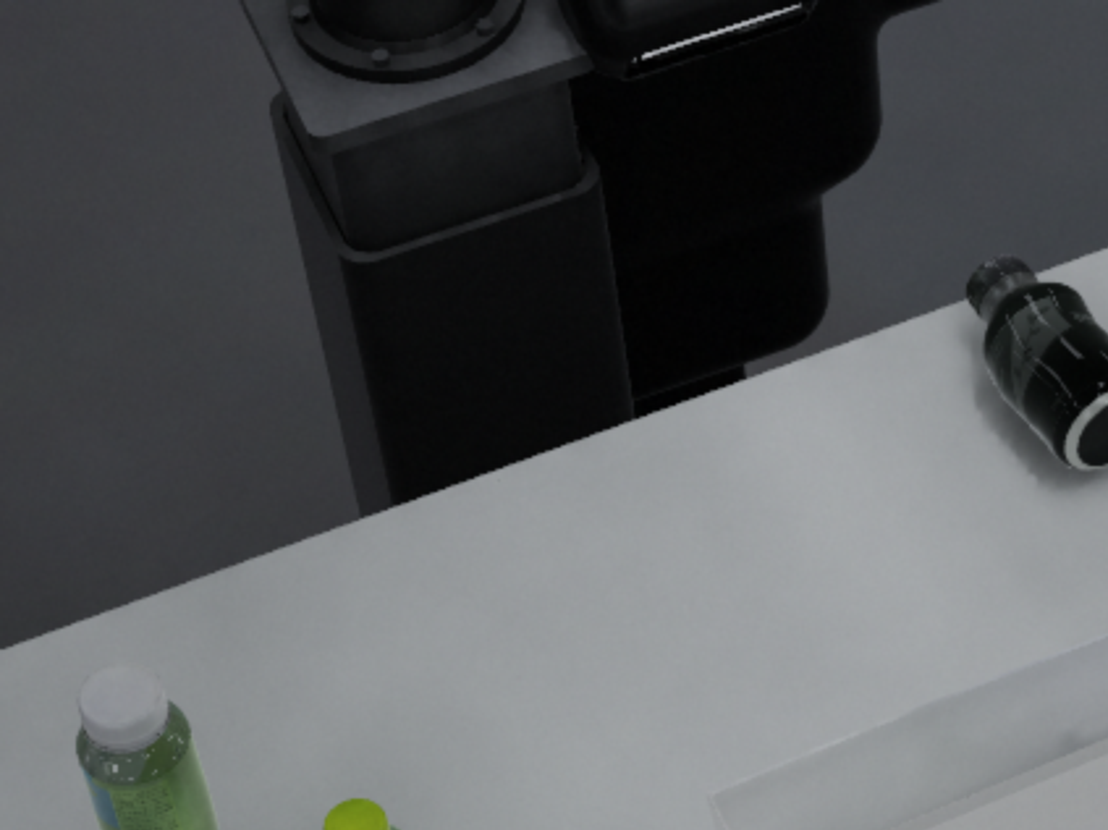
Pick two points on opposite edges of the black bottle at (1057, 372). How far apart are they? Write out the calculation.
Actual size ≈ 6.5 cm
Edge pixels: (1013, 410), (1105, 332)
Size in pixels = √((1105 - 1013)² + (410 - 332)²) = 121 px
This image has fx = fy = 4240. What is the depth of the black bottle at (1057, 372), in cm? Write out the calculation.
Distance = focal length · actual size / size in pixels = 4240 · 6.5 / 121 = 227.8 cm
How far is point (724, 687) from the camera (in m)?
2.22
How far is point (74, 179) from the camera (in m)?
3.62
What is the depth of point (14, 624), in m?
3.30
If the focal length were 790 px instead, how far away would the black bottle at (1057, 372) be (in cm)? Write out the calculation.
Distance = focal length · actual size / size in pixels = 790 · 6.5 / 121 = 42.4 cm
